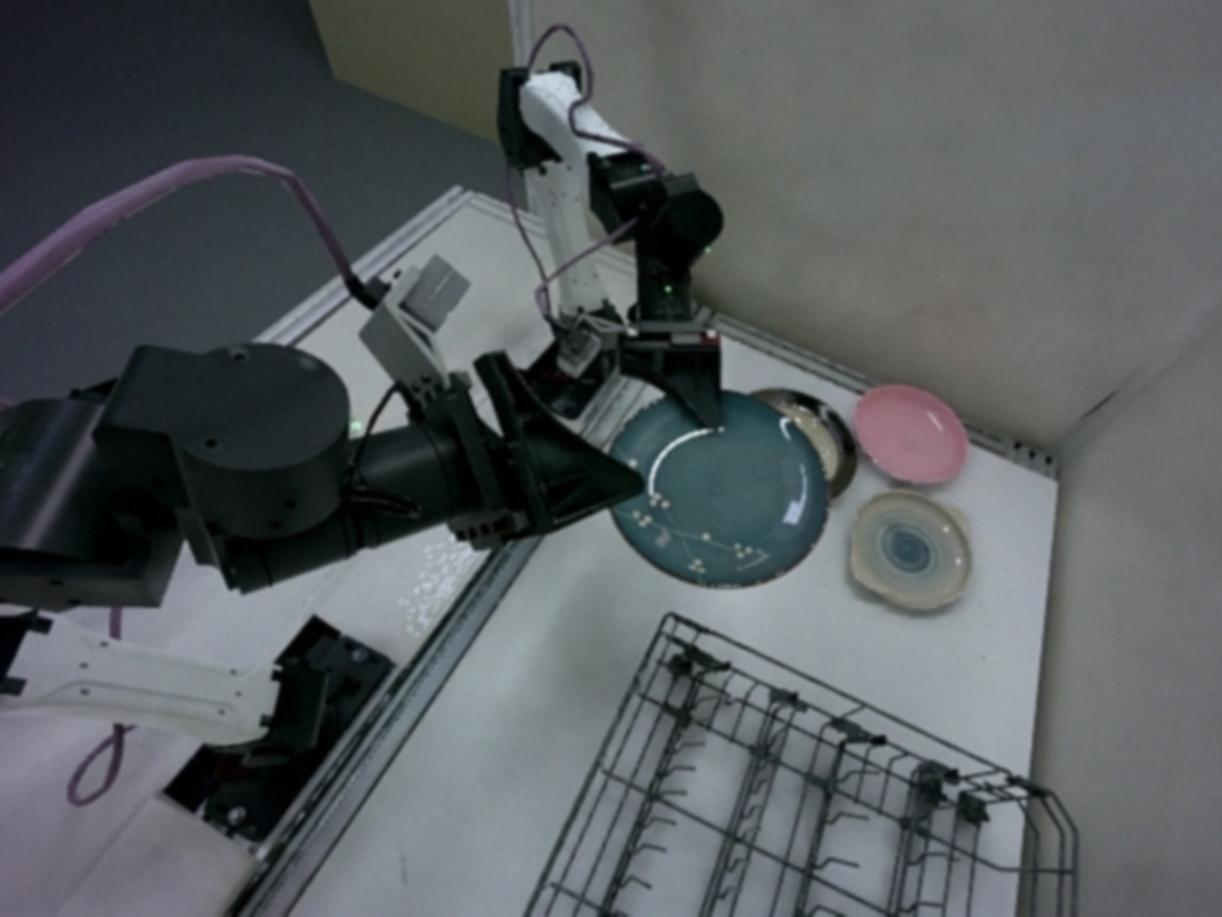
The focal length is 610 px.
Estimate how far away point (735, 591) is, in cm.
84.5
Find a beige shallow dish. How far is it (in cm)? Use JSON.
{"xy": [919, 532], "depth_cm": 93.1}
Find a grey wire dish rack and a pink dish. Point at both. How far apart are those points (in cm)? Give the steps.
Grey wire dish rack: at (973, 804), depth ≈ 71.3 cm
Pink dish: at (919, 428), depth ≈ 105.5 cm
Difference in the image plane ≈ 46.2 cm
Depth difference = 105.5 - 71.3 = 34.2 cm
Total distance = sqrt(difference in the image plane^2 + depth difference^2) = sqrt(46.2^2 + 34.2^2) = 57.5 cm
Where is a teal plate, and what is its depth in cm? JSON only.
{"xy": [722, 517], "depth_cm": 56.8}
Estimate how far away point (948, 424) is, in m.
1.057
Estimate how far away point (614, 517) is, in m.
0.530
